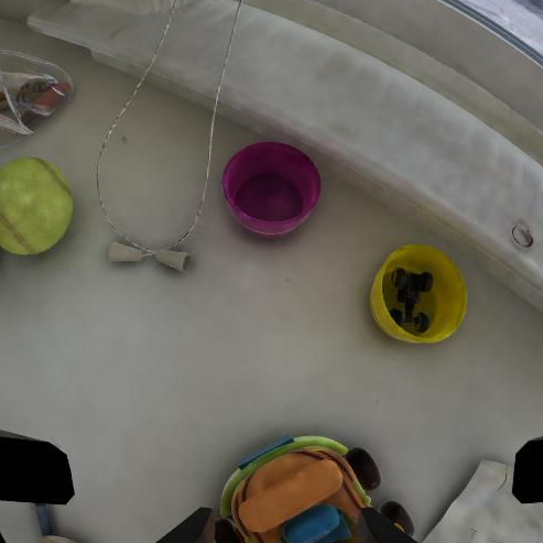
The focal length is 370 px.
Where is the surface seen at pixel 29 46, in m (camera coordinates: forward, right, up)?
(0.289, -0.272, 0.247)

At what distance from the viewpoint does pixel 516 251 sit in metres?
0.167

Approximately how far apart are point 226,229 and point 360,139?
0.104 metres

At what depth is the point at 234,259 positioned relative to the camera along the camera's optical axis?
0.230 metres

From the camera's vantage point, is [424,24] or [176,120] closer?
[424,24]

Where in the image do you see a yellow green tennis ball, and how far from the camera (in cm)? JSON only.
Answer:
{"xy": [41, 215], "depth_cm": 18.0}

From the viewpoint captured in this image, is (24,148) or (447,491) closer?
(447,491)

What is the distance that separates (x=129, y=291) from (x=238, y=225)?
0.082m

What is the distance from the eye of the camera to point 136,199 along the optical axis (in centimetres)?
23.8

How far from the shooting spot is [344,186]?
0.253 meters

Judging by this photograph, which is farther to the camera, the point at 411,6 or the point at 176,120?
the point at 176,120

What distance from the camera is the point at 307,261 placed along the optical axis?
233mm

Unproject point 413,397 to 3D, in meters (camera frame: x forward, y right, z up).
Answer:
(0.210, 0.090, -0.080)

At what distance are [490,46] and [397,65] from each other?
6.4 centimetres

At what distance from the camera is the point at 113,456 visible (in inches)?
7.30

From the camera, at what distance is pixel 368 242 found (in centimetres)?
24.1

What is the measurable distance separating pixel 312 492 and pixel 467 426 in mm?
134

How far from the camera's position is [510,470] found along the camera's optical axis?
19.0cm

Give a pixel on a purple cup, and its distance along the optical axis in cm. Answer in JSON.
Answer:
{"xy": [280, 183], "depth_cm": 24.4}
